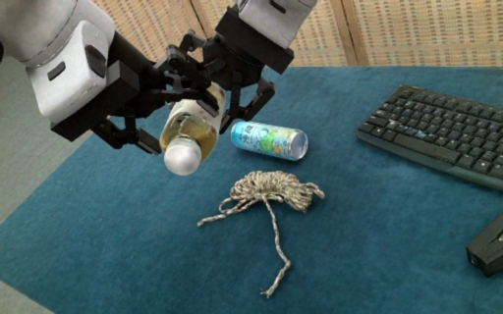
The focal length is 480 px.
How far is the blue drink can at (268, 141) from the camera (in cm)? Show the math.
Real span ≈ 5.5 cm
Edge pixels: (266, 154), (271, 125)
Span in the image = √((271 − 266)² + (154 − 125)²) = 29 px
Distance from the camera = focal length × real span ÷ span in the image = 480 × 5.5 ÷ 29 = 91.0 cm
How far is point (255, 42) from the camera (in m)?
0.526
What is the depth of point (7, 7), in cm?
38.9
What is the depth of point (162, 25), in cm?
145.1
